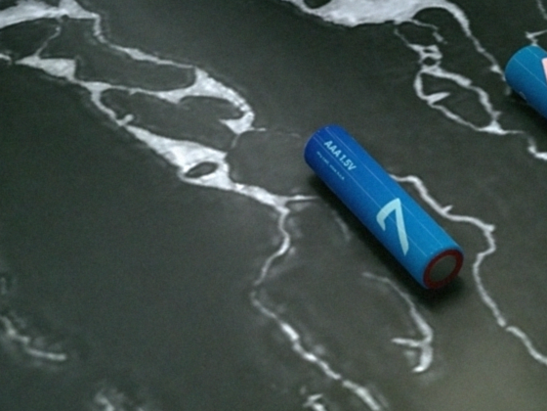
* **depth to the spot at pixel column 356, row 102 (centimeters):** 42.1
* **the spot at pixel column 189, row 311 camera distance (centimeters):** 37.9
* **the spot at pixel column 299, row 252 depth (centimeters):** 38.9
